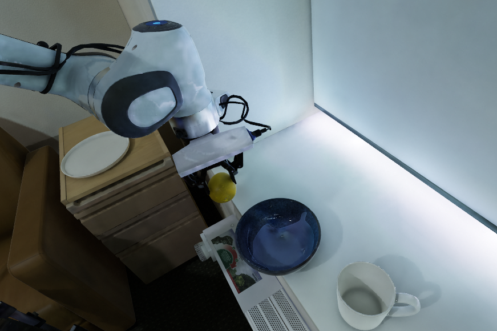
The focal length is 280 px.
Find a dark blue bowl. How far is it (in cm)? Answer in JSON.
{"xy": [270, 238], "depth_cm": 66.3}
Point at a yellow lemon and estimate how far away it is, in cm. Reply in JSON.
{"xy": [224, 189], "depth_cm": 61.5}
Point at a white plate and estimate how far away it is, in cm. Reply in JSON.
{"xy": [84, 158], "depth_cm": 110.2}
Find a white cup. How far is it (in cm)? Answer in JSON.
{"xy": [363, 304], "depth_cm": 53.2}
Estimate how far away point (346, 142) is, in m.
0.873
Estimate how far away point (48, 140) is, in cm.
150.6
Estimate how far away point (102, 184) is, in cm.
99.8
